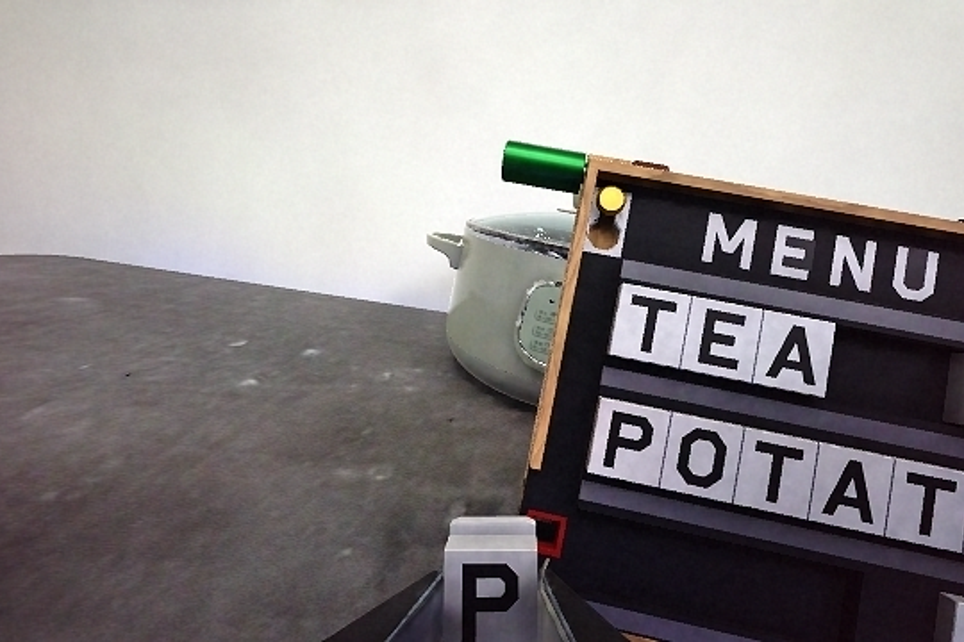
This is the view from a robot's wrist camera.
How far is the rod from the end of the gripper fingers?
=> 13.4 cm
